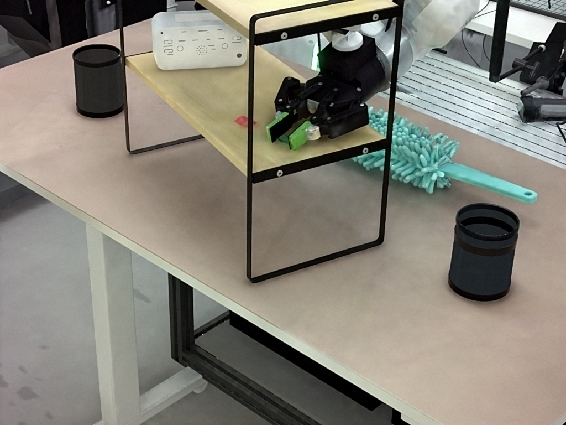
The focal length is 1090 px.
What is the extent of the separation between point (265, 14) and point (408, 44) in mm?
300

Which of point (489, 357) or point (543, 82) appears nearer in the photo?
point (489, 357)

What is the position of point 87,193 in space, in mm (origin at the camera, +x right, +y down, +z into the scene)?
(-284, -28, 1585)

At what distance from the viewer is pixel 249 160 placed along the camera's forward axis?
4.285 ft

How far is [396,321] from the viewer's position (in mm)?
1339

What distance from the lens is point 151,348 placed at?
2648 mm

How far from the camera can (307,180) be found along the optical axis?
1.631 meters

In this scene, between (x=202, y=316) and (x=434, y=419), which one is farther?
(x=202, y=316)

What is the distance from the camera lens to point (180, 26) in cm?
153.6

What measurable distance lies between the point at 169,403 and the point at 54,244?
0.797 meters

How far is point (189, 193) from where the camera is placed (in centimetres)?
159.1

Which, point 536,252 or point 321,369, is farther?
point 321,369

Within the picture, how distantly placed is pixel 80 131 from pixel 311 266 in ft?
1.698

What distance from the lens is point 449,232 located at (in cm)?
151.7

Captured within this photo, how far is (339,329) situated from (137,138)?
572 millimetres

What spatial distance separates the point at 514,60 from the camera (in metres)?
2.118

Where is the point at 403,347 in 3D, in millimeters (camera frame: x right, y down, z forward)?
(143, 160, 1296)
